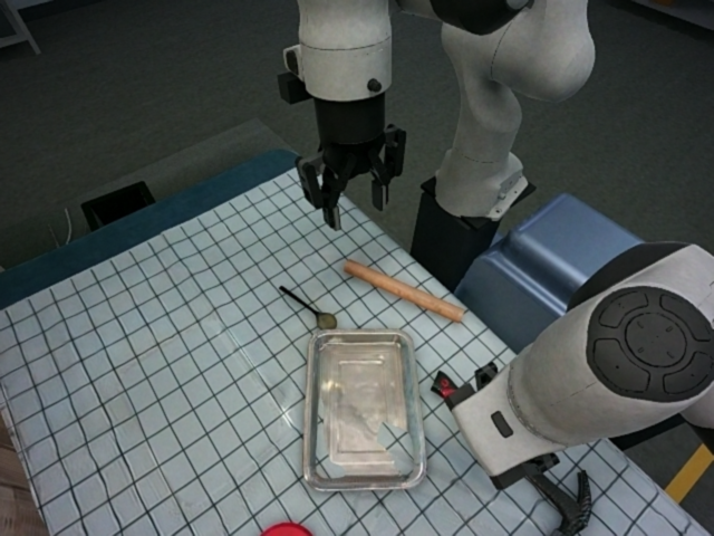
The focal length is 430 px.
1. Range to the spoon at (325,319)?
Approximately 29.7 inches.
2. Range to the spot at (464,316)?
I'd estimate 30.7 inches.
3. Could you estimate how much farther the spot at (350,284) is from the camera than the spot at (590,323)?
by 21.9 inches
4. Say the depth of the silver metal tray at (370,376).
Around 27.9 inches.
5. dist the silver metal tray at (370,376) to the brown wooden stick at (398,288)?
I get 6.8 inches.
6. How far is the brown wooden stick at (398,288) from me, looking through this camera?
Roughly 31.0 inches from the viewpoint.
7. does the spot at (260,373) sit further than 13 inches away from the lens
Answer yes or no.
Yes.
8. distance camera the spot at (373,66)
It's roughly 15.5 inches from the lens.
